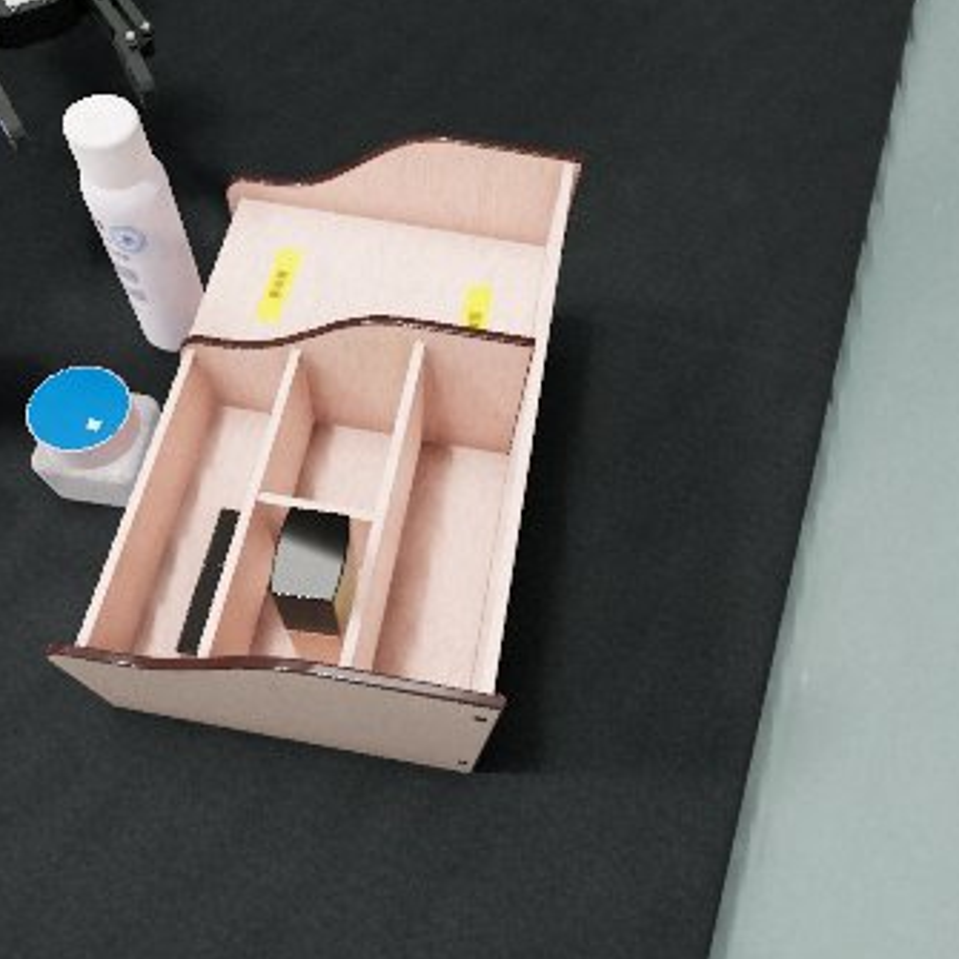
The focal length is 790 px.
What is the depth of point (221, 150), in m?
0.576
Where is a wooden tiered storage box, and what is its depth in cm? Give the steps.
Pixel: (310, 390)
Edges: (264, 735), (376, 149)
Span in the image = sqrt((376 - 264)^2 + (735 - 149)^2) = 597 px
Physical span ≈ 30.0 cm
Distance = focal length * physical span / span in the image = 790 * 30.0 / 597 = 39.7 cm
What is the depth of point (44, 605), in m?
0.437
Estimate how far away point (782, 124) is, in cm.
60.5
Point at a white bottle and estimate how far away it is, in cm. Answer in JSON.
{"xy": [164, 304], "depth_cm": 46.4}
